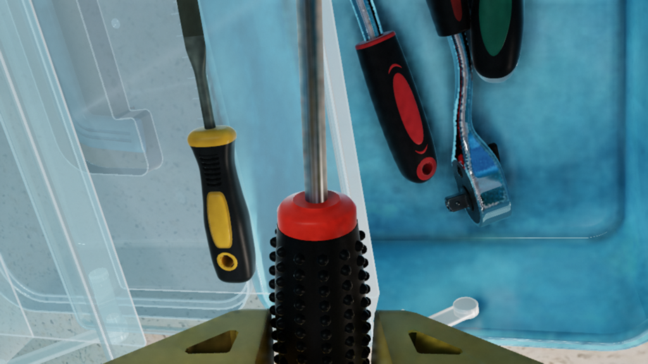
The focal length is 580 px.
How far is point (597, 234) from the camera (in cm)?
25.9
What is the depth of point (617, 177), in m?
0.25
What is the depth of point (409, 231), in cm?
28.9
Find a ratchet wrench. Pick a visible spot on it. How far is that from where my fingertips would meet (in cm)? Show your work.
Where the fingertips would meet: at (322, 334), depth ≈ 8.7 cm
Ratchet wrench: at (399, 82), depth ≈ 24.2 cm
Forward = object depth - fingertip depth = 24.2 - 8.7 = 15.5 cm
Right of the fingertips ≈ 3.2 cm
Down from the fingertips ≈ -6.5 cm
Distance = √(forward² + right² + down²) = √(15.5² + 3.2² + (-6.5)²) = 17.1 cm
